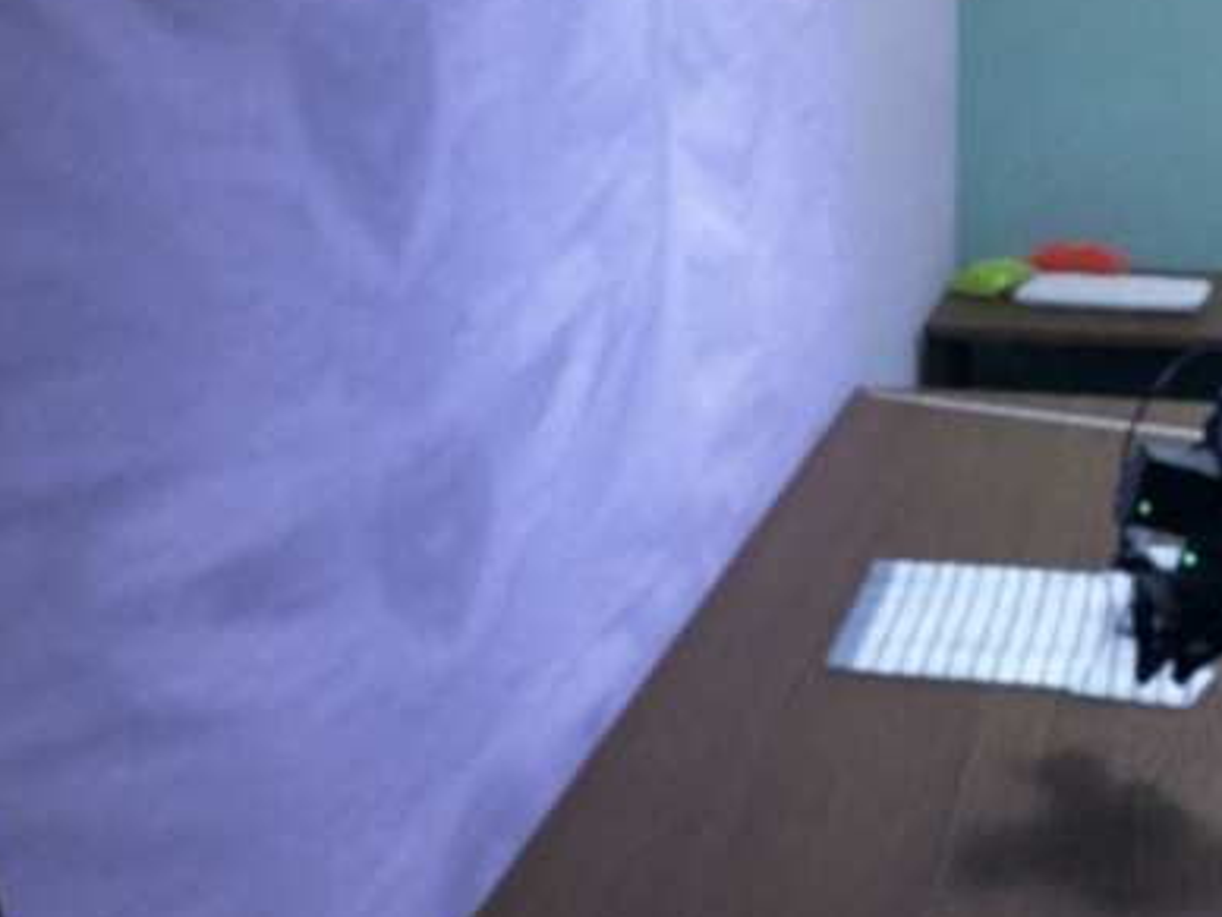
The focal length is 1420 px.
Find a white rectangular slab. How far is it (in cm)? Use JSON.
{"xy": [1103, 288], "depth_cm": 303.3}
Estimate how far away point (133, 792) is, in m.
0.830
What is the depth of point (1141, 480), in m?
1.217
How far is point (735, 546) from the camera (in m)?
1.901
